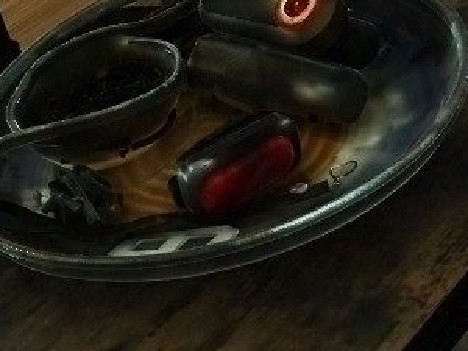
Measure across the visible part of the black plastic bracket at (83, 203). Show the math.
Physical size ≈ 3.6 cm
Endpoints: (51, 178), (105, 221)
Size in pixels = sqrt((105 - 51)^2 + (221 - 178)^2) = 69 px
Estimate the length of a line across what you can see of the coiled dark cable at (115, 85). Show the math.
Physical size ≈ 6.4 cm
Endpoints: (54, 116), (152, 67)
Size in pixels = sqrt((152 - 54)^2 + (116 - 67)^2) = 110 px
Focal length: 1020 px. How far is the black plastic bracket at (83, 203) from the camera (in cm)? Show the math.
Depth = focal length * physical size / size in pixels = 1020 * 3.6 / 69 = 53.2 cm
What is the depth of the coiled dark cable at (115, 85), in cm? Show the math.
Depth = focal length * physical size / size in pixels = 1020 * 6.4 / 110 = 59.3 cm
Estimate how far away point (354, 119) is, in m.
0.520
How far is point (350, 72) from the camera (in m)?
0.509
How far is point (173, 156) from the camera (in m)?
0.547
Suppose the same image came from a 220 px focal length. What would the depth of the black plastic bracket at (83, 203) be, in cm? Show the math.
Depth = focal length * physical size / size in pixels = 220 * 3.6 / 69 = 11.5 cm
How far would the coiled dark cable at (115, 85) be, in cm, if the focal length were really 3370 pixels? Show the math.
Depth = focal length * physical size / size in pixels = 3370 * 6.4 / 110 = 196.1 cm
